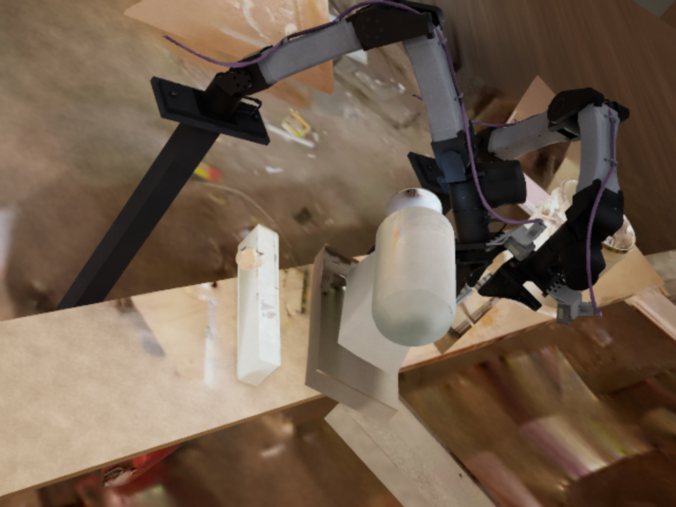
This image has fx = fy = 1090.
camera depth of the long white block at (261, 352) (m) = 1.5
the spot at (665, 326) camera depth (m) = 2.5
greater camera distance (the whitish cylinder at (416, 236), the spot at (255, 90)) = spot at (255, 90)
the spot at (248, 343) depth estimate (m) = 1.6
